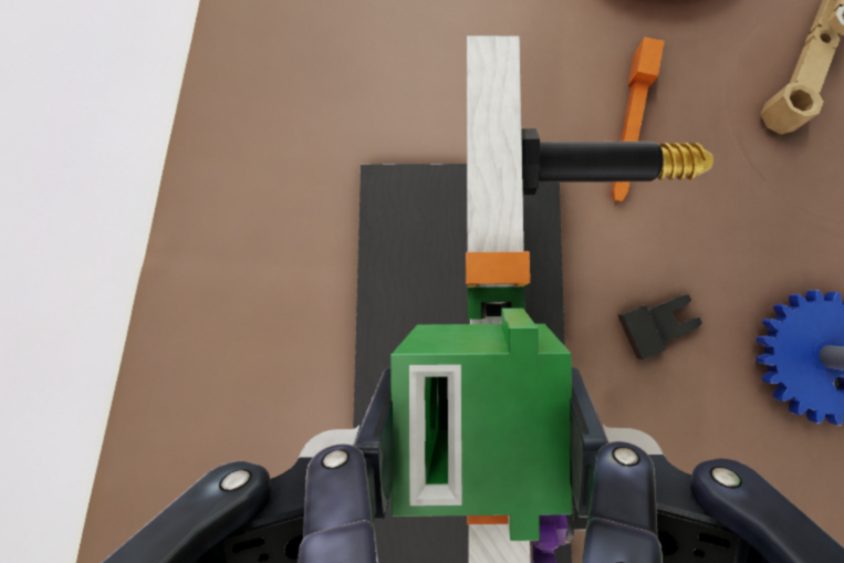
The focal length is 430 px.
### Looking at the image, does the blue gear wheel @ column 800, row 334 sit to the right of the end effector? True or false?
True.

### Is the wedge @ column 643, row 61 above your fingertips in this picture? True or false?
True.

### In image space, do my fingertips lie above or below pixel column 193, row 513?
Above.

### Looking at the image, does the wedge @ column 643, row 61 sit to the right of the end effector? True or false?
True.

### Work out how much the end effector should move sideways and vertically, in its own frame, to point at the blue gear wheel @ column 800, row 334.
Right by 257 millimetres; down by 77 millimetres.

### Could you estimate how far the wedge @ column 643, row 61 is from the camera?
380 millimetres.

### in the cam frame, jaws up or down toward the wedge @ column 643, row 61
Up.

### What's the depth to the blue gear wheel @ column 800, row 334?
352 millimetres.

